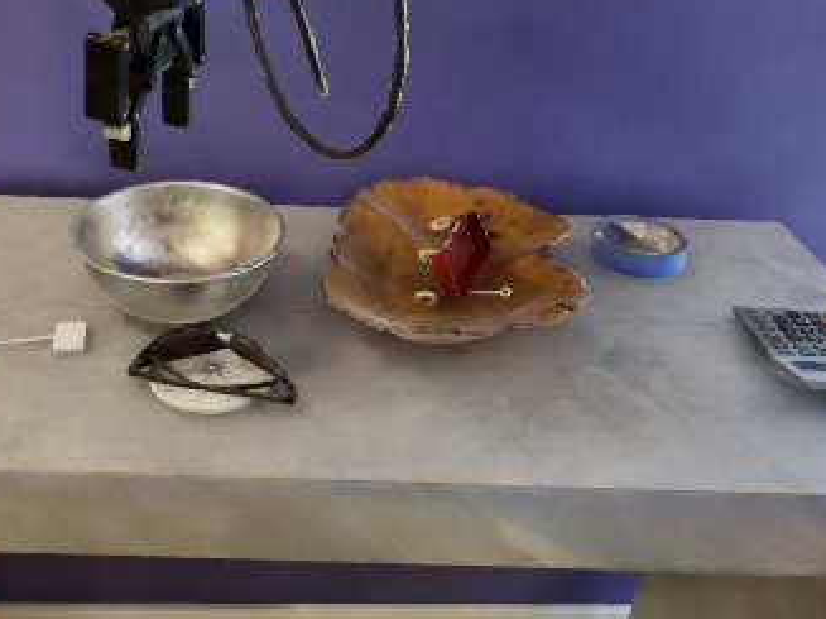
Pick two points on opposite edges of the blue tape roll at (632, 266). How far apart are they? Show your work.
Real size ≈ 9.7 cm
Opposite edges: (588, 246), (687, 246)
Size in the image = 687 − 588 = 99 px
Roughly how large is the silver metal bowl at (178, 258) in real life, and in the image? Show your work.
Real size ≈ 17.4 cm
Opposite edges: (76, 252), (277, 252)
Size in the image = 277 − 76 = 201 px
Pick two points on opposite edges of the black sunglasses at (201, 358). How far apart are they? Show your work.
Real size ≈ 11.4 cm
Opposite edges: (143, 348), (282, 372)
Size in the image = √((282 − 143)² + (372 − 348)²) = 141 px
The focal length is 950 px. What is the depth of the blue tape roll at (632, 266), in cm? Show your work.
Depth = focal length × real size / size in the image = 950 × 9.7 / 99 = 93.1 cm
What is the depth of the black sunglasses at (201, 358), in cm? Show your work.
Depth = focal length × real size / size in the image = 950 × 11.4 / 141 = 76.8 cm
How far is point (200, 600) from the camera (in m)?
1.396
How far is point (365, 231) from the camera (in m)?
0.956
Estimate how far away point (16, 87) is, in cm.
102.4
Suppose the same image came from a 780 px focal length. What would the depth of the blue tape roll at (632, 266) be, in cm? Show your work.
Depth = focal length × real size / size in the image = 780 × 9.7 / 99 = 76.4 cm
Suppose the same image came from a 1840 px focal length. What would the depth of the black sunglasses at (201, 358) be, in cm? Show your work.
Depth = focal length × real size / size in the image = 1840 × 11.4 / 141 = 148.8 cm
